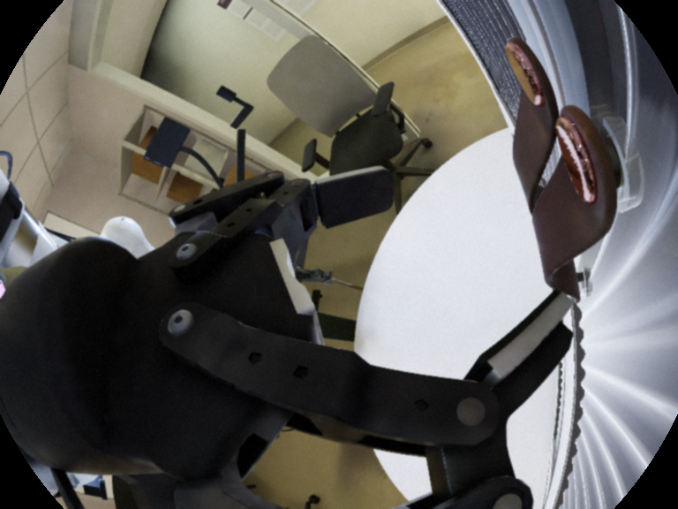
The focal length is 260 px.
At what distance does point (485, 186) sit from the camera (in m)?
0.496

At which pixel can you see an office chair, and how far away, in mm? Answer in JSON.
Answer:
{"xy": [327, 103], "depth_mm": 1329}

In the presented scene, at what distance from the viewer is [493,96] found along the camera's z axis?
129.5 centimetres

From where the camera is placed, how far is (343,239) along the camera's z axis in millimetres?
1926

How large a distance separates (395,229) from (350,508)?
1.694 m

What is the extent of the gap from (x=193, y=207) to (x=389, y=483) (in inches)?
62.29

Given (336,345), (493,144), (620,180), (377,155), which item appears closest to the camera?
(620,180)

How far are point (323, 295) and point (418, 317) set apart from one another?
140.3cm

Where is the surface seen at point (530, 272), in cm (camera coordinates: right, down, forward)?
(34.7, 3.3, 37.9)

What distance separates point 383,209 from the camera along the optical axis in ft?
0.407

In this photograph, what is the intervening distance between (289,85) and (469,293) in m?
1.414

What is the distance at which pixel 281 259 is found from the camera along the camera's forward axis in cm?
6.9

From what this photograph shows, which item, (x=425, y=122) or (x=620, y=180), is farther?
(x=425, y=122)

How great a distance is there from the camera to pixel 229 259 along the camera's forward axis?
70 mm

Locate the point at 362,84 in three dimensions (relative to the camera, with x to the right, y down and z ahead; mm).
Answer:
(125, -906, 1167)

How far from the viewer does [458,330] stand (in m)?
0.449

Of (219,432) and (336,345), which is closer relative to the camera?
(219,432)

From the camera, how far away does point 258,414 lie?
0.040m
